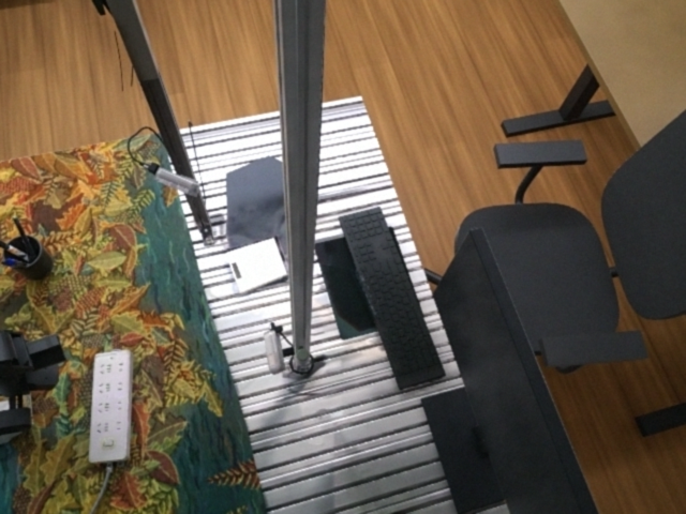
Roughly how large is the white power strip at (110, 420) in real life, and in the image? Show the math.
Real size ≈ 25.2 cm
Endpoints: (108, 470), (115, 349)
Size in the image = √((115 − 108)² + (470 − 349)²) = 121 px
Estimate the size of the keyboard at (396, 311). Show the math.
Real size ≈ 45.2 cm
Endpoints: (361, 211), (422, 383)
Size in the image = √((422 − 361)² + (383 − 211)²) = 182 px
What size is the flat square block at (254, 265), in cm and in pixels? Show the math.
Real size ≈ 12.2 cm
Endpoints: (232, 273), (280, 257)
Size in the image = √((280 − 232)² + (273 − 257)²) = 51 px
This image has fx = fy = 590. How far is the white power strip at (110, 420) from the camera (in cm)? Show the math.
Distance = focal length × real size / size in the image = 590 × 25.2 / 121 = 122.9 cm
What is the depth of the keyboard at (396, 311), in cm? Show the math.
Distance = focal length × real size / size in the image = 590 × 45.2 / 182 = 146.5 cm
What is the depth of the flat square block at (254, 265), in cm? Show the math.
Distance = focal length × real size / size in the image = 590 × 12.2 / 51 = 141.1 cm
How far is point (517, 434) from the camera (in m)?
1.014
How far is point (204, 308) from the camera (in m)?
1.386
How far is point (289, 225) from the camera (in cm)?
66.5
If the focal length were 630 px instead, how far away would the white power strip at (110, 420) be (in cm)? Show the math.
Distance = focal length × real size / size in the image = 630 × 25.2 / 121 = 131.2 cm
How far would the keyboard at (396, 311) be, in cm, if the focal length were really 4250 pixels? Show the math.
Distance = focal length × real size / size in the image = 4250 × 45.2 / 182 = 1055.5 cm
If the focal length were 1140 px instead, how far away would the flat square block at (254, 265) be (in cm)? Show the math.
Distance = focal length × real size / size in the image = 1140 × 12.2 / 51 = 272.7 cm
